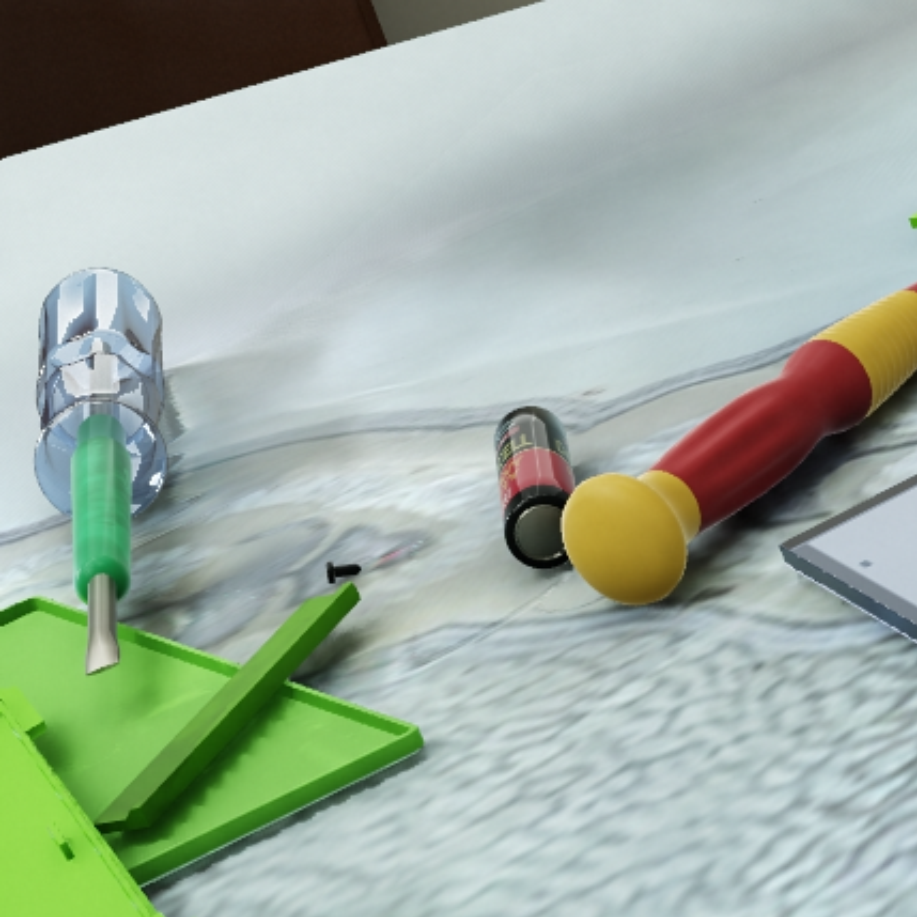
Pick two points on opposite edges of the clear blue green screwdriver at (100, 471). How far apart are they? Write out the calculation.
Real size ≈ 2.0 cm
Edge pixels: (34, 471), (166, 471)
Size in the image = 166 - 34 = 132 px
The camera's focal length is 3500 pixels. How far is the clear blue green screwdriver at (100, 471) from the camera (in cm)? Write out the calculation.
Depth = focal length · real size / size in the image = 3500 · 2.0 / 132 = 53.0 cm
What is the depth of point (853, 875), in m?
0.344
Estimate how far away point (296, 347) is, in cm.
60.5
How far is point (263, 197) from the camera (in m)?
0.728
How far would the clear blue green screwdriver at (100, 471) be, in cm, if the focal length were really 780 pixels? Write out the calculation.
Depth = focal length · real size / size in the image = 780 · 2.0 / 132 = 11.8 cm
